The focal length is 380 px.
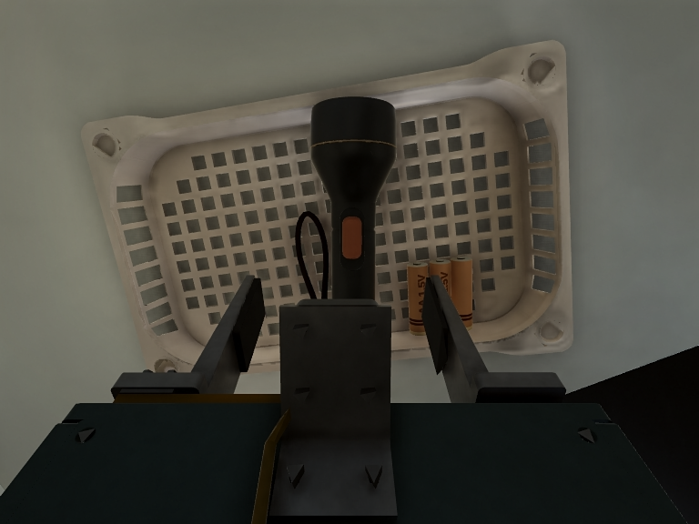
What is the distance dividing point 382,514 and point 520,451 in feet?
0.127

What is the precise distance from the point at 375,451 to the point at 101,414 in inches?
2.97

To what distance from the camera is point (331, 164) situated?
20.5 cm

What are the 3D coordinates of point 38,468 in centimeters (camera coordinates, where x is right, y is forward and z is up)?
(-7.4, 9.0, -4.9)

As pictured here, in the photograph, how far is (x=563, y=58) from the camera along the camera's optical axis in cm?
20.3

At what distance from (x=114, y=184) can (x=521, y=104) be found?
252 millimetres

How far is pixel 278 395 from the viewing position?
115mm

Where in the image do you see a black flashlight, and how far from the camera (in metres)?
(350,129), 0.197 metres

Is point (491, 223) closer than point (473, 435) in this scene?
No

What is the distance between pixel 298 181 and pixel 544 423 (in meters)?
0.203

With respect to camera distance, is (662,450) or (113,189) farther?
(662,450)

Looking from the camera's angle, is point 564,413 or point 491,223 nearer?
point 564,413

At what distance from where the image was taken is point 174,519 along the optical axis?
8.0 cm

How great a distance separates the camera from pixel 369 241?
220 millimetres

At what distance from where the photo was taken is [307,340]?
91 mm

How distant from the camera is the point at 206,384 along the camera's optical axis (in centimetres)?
12.2

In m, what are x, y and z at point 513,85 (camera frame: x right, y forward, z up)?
(0.091, 0.209, 0.098)

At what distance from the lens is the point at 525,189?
24.5 centimetres

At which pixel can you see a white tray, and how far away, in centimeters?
(164,156), 25.7 centimeters
